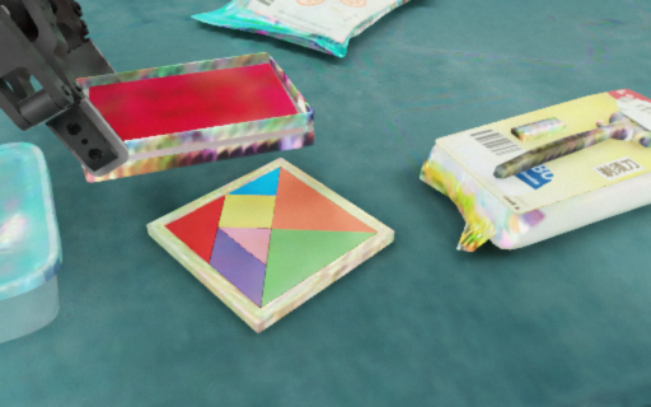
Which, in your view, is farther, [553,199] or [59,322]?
[553,199]

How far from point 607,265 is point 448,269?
0.104 meters

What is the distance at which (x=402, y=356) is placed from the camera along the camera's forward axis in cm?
34.7

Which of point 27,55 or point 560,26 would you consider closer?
point 27,55

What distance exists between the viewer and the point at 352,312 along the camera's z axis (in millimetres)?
372

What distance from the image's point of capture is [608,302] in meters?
0.380

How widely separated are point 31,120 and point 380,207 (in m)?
0.249

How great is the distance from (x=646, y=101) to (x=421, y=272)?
24.3 cm

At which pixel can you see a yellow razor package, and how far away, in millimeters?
(596, 158), 427 millimeters

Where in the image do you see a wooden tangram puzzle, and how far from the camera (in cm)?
(163, 235), 41.1 cm

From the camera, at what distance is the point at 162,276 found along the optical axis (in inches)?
15.51

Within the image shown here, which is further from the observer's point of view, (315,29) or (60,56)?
(315,29)

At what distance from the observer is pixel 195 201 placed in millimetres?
440

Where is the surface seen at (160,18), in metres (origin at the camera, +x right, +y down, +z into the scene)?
(-0.189, -0.212, 0.717)

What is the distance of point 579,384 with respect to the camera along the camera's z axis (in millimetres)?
334

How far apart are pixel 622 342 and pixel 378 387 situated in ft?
0.473

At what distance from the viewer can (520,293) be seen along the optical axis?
0.386 metres

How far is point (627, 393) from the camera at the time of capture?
33.0 cm

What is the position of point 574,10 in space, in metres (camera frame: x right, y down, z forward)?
(0.297, -0.230, 0.747)
